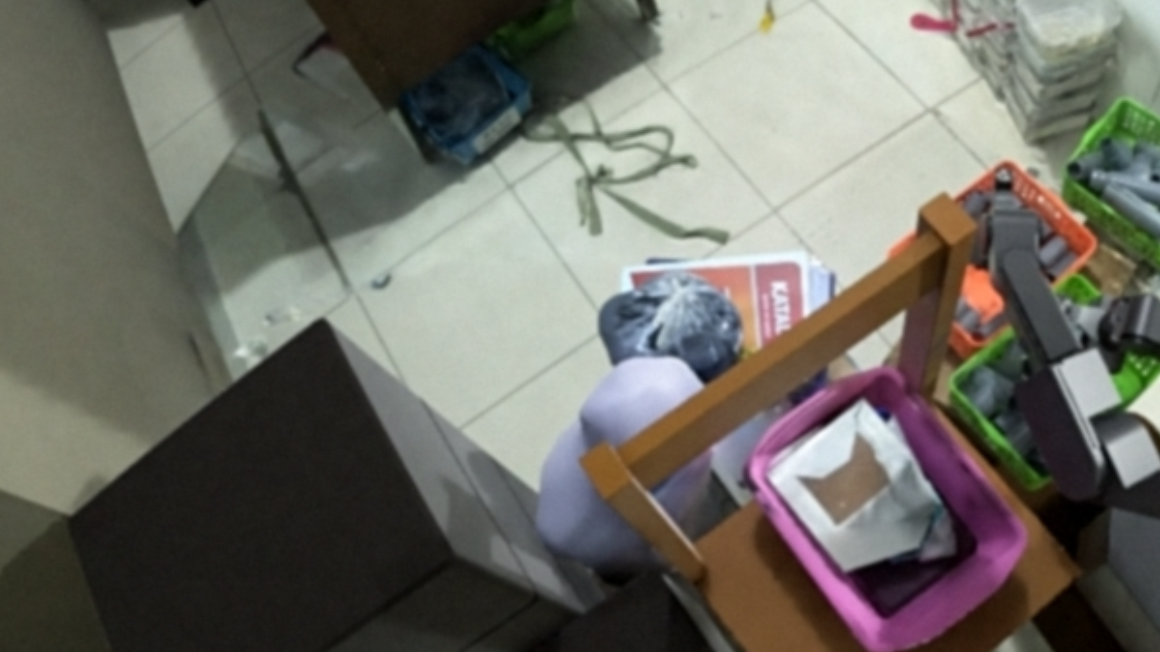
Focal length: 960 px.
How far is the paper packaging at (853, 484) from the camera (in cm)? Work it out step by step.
True size ≈ 18.8 cm
Endpoints: (815, 436), (907, 551)
Size in the image = √((907 − 815)² + (551 − 436)²) = 147 px
Distance = focal length × true size / size in the image = 960 × 18.8 / 147 = 122.8 cm
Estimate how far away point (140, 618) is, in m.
0.912
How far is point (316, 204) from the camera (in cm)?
205.7
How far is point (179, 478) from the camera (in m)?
0.960
